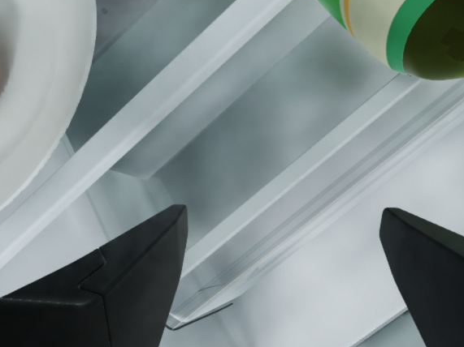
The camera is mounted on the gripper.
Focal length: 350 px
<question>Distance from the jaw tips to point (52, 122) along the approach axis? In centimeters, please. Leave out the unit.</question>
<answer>4.4</answer>
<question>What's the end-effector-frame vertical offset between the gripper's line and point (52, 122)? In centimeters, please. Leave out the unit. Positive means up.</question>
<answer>2.1</answer>
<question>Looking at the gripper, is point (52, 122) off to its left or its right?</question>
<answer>left</answer>
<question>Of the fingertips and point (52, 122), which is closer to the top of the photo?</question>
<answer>point (52, 122)</answer>
